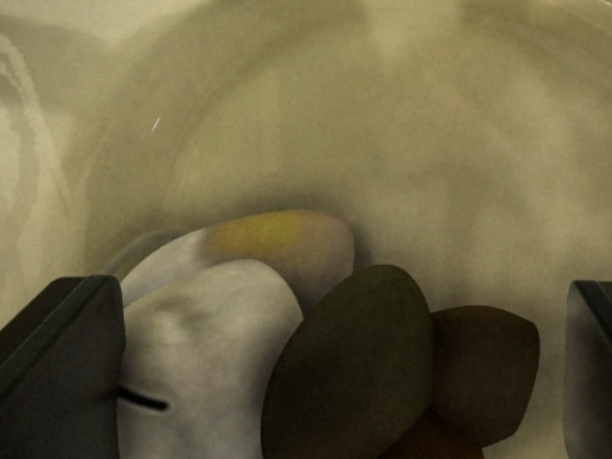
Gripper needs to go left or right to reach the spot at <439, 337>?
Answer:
Right for the spot at <439, 337>.
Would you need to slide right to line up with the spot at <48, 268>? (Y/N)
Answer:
N.
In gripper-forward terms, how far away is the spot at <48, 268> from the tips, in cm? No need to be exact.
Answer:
Close to 3 centimetres.
